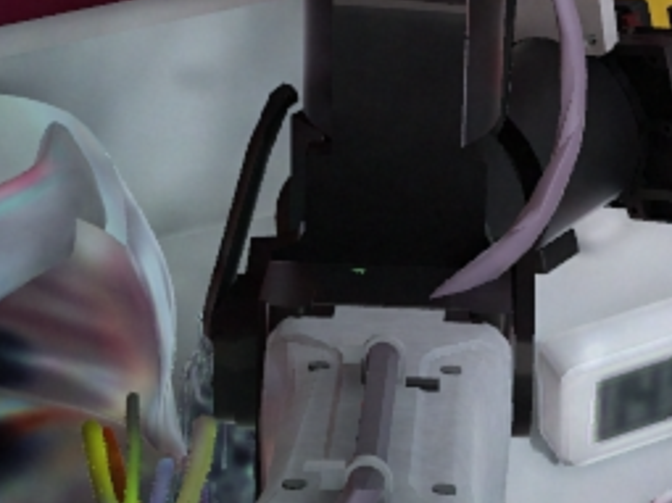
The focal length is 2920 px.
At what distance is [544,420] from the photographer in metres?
0.99

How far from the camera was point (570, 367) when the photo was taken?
96.7cm

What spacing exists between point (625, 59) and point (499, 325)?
16.6cm

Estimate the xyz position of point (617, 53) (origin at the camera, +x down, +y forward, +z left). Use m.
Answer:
(-0.060, 0.881, -0.085)

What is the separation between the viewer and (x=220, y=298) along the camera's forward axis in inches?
31.30

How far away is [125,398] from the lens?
0.92 metres

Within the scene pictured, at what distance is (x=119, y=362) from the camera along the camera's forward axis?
36.06 inches

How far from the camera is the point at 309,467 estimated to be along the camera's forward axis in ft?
1.99

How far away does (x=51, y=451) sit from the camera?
38.02 inches

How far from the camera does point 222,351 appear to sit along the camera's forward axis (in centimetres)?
78.4

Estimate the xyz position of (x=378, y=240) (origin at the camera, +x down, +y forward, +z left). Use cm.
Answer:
(-0.3, 81.1, -1.2)

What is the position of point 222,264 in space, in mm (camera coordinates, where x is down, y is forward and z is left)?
(4, 801, 31)

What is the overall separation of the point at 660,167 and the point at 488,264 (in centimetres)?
13.2

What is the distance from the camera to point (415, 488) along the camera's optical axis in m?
0.63
